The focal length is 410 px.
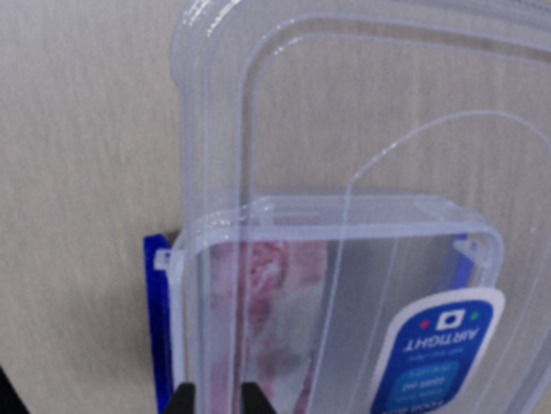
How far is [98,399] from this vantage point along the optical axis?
236 mm

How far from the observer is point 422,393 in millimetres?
120

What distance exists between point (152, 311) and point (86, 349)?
0.07m

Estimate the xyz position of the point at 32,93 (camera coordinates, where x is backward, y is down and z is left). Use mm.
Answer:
(-158, -51, 110)

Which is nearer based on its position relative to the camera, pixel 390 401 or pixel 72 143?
pixel 390 401

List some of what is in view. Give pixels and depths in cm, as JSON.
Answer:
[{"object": "clear lid", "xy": [452, 159], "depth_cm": 8.7}]

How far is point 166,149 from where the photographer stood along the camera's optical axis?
0.18m

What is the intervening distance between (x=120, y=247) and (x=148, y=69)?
90 millimetres

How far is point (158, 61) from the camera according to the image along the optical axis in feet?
0.54

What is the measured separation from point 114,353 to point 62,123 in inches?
5.47

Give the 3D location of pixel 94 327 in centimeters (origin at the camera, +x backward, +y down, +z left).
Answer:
(-21.2, 7.1, 10.1)

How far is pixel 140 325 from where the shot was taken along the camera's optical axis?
0.22m

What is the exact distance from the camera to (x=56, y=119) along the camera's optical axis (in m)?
0.17

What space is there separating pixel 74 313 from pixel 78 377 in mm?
55

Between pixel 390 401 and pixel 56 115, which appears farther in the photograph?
pixel 56 115

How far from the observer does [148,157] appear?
0.18 meters

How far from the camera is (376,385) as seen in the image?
0.11m
